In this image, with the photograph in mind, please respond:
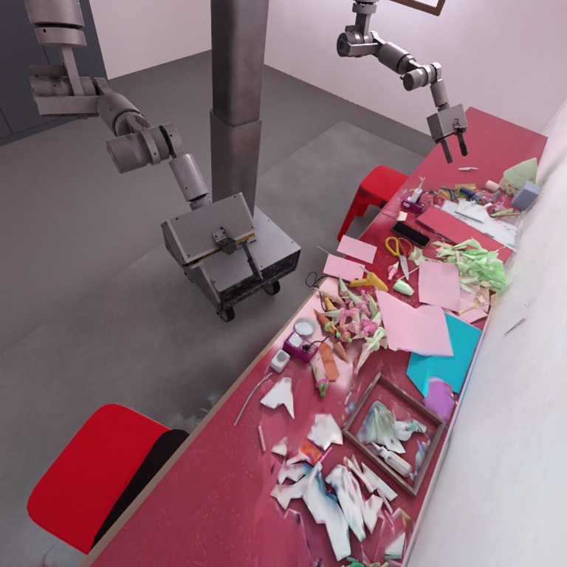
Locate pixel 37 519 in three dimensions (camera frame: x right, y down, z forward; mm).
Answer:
(-671, 642, 939)

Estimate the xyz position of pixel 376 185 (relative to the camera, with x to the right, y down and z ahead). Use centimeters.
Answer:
(58.2, -61.5, 216.6)

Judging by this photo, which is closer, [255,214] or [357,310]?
[357,310]

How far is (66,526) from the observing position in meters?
0.939

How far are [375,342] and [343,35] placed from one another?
1137 millimetres

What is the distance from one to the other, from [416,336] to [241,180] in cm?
91.7

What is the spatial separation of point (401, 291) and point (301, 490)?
30.20 inches

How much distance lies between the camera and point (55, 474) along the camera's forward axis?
1.006 m

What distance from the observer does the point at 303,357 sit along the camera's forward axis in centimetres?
105.2

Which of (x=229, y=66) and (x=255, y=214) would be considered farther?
(x=255, y=214)

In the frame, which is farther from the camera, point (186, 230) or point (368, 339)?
point (368, 339)

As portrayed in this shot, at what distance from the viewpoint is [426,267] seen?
1.374 metres

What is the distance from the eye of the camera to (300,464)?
88.1 centimetres

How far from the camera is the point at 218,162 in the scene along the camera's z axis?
1.405 metres

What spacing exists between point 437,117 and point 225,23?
74.6cm

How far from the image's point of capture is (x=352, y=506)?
32.46 inches

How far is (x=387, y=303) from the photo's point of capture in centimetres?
115.2
